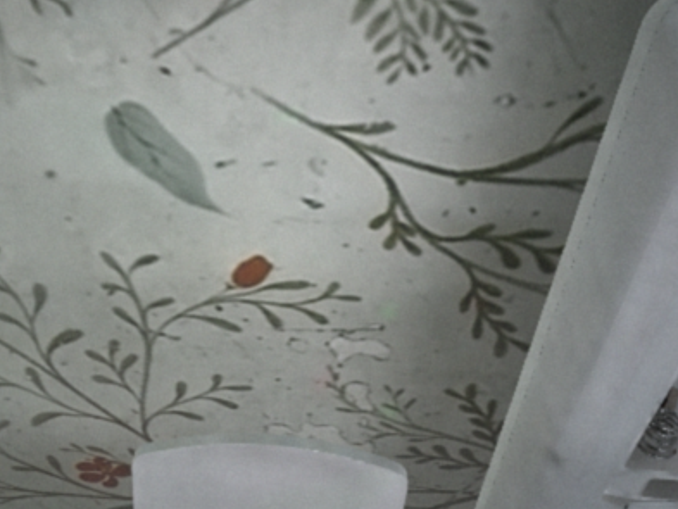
Depth order question: does the spot at 97,206 come after the spot at 257,385 going away from the camera? (Y/N) Answer: N.
Estimate the camera's range to the spot at 468,276. Round it. Tell me briefly. Answer: The distance from the camera to the spot at 468,276 is 17 cm.
Compute the depth of the spot at 495,371 in camera coordinates. Round it. Tell me briefly. Answer: Relative to the camera, the spot at 495,371 sits at a depth of 19 cm.
At what distance from the camera does the spot at 57,385 appear? Round it. Tell me briefly. Answer: In camera coordinates, the spot at 57,385 has a depth of 19 cm.
How far is the spot at 587,477 from me, looking through this camera? Round it. Tell me briefly. Answer: The distance between the lens and the spot at 587,477 is 12 cm.
